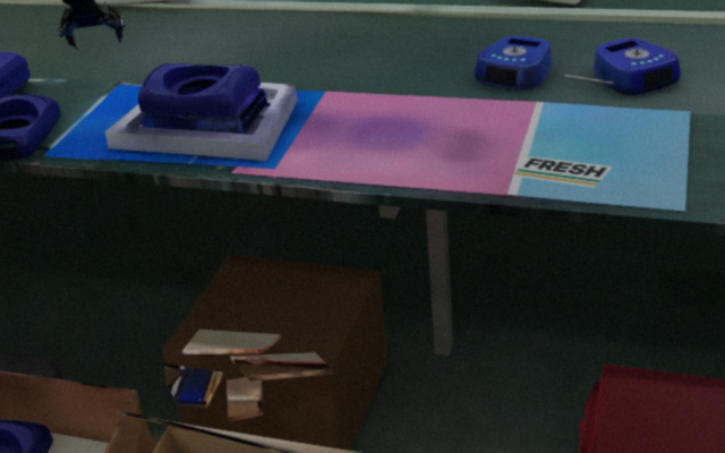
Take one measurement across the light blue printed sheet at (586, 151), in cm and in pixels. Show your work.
Real size ≈ 30.2 cm
Endpoints: (522, 146), (687, 161)
Apparent size = √((687 − 522)² + (161 − 146)²) = 166 px
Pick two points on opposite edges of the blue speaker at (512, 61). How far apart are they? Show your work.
Real size ≈ 16.7 cm
Endpoints: (476, 58), (550, 65)
Apparent size = √((550 − 476)² + (65 − 58)²) = 74 px
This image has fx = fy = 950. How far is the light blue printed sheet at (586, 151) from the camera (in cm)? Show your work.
Distance = focal length × real size ÷ apparent size = 950 × 30.2 ÷ 166 = 172.8 cm
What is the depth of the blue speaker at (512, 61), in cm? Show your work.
Distance = focal length × real size ÷ apparent size = 950 × 16.7 ÷ 74 = 214.4 cm
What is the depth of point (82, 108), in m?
2.159
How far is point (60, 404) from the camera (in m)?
1.772
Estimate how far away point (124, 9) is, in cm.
275.3
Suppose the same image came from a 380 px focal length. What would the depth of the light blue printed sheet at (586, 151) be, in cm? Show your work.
Distance = focal length × real size ÷ apparent size = 380 × 30.2 ÷ 166 = 69.1 cm
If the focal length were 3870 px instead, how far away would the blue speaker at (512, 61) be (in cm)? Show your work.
Distance = focal length × real size ÷ apparent size = 3870 × 16.7 ÷ 74 = 873.4 cm
